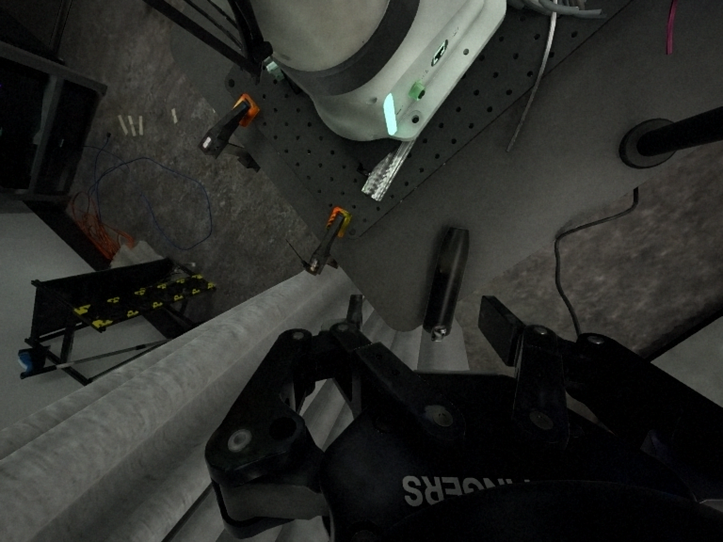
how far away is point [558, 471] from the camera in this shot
About 6.1 cm.
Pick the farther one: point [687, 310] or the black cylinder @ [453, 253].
Point [687, 310].
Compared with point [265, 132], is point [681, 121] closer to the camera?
Yep.
